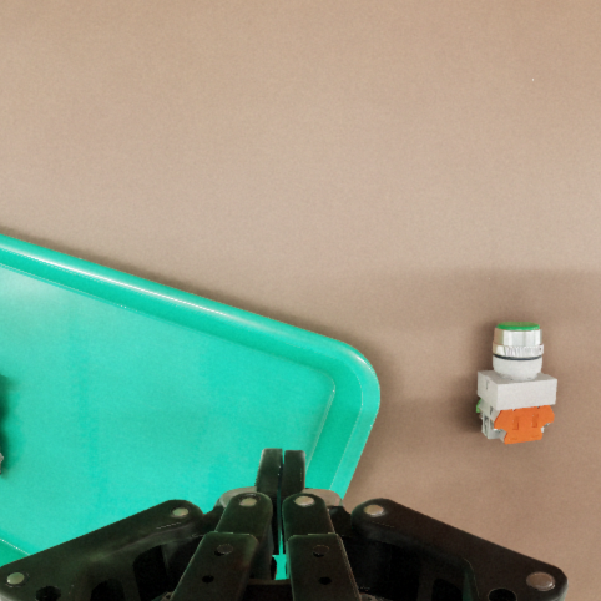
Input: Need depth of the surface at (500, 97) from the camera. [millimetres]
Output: 223 mm
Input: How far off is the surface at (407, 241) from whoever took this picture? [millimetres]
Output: 231 mm
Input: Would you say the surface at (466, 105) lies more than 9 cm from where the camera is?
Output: Yes
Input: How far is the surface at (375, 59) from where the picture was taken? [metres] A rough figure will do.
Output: 0.22 m
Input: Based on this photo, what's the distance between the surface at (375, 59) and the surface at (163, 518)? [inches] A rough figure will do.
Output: 9 in
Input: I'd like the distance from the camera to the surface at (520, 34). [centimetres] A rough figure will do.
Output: 22 cm
